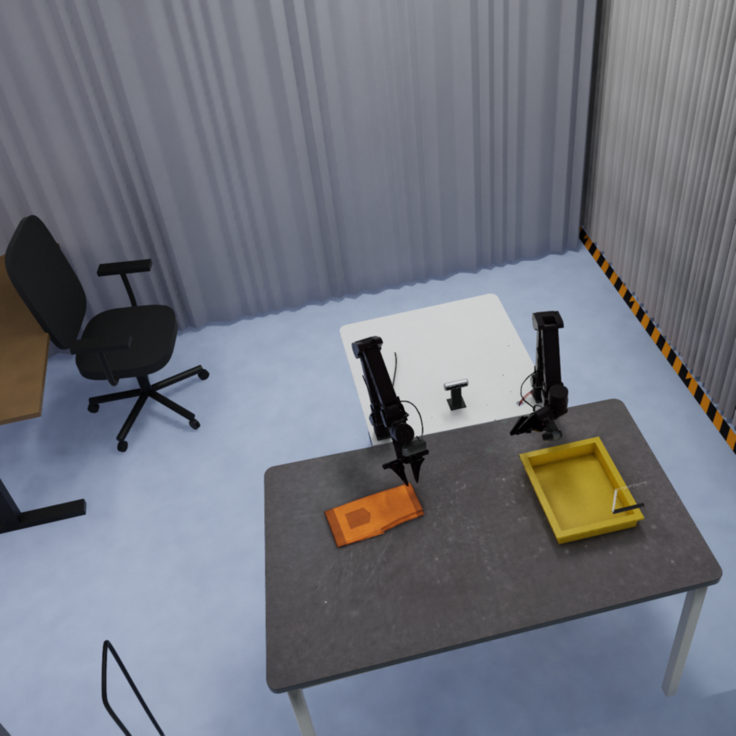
(1) which is deeper the orange garment located at [360, 526] or the point at [726, 165]
Solution: point at [726, 165]
(2) How far is the tub located at [578, 485] from me, looking through this camera, in meters? A rough figure will do.
Solution: 2.8
(3) Which of the point at [721, 372] or the point at [599, 503] is the shorter distance from the camera?
Solution: point at [599, 503]
(4) distance from camera to the point at [299, 497], in meters? A rough figure will do.
Solution: 2.9
(5) Taking depth into account, what's the distance between the point at [594, 594] and the orange garment located at [360, 526], in meters? A rough figure will do.
Solution: 0.8
